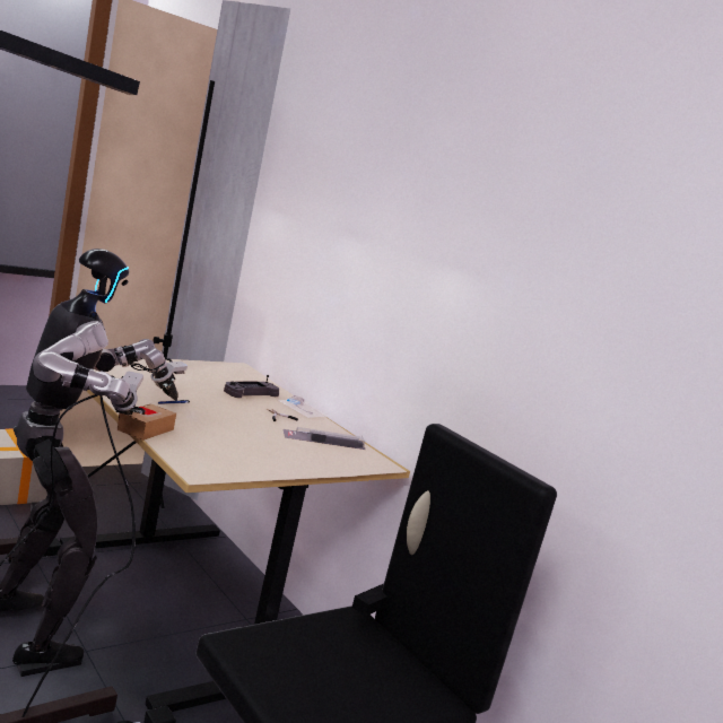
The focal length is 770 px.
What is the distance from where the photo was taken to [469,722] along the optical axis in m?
1.836

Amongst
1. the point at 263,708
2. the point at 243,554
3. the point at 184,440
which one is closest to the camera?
the point at 263,708

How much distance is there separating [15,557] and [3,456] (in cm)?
81.9

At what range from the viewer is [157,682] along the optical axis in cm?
244.1

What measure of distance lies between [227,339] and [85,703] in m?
1.784

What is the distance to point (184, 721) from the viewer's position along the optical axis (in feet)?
7.561

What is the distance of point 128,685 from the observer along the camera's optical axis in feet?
7.876

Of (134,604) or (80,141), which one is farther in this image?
(80,141)

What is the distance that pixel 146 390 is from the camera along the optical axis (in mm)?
2726

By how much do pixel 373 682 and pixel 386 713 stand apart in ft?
0.350

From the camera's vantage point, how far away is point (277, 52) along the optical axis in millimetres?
3283

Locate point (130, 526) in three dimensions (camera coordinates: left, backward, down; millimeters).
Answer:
(1010, -3367, 724)

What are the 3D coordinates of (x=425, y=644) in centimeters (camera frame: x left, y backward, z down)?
(-16.5, -198.9, 73.1)

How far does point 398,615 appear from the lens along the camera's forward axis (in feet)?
6.803

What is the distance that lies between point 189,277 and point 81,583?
1648 mm

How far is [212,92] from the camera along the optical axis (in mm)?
3376

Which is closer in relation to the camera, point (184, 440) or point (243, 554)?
point (184, 440)
